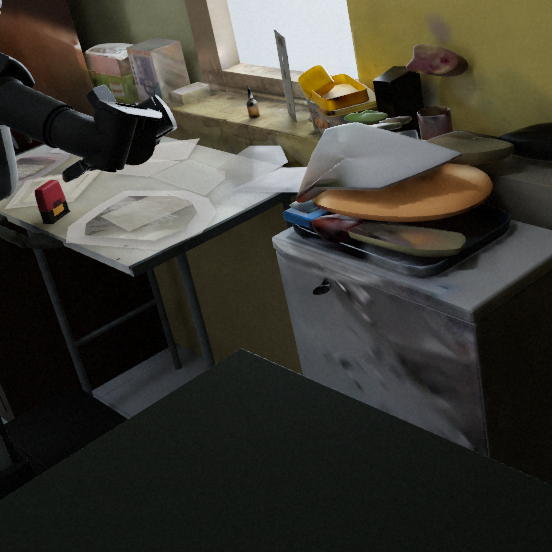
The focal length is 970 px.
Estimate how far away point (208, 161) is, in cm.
256.8
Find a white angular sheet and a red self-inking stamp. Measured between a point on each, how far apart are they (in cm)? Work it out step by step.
White angular sheet: pixel (342, 165), depth ≈ 195.9 cm
Red self-inking stamp: pixel (44, 197), depth ≈ 230.9 cm
Gap across the image ≈ 72.2 cm
Depth gap = 230.9 - 195.9 = 35.0 cm
Straight-line distance = sqrt(gap across the image^2 + depth gap^2) = sqrt(72.2^2 + 35.0^2) = 80.2 cm
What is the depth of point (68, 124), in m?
1.749
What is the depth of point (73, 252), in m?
3.118
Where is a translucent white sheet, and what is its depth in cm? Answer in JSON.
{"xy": [284, 175], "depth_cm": 238.5}
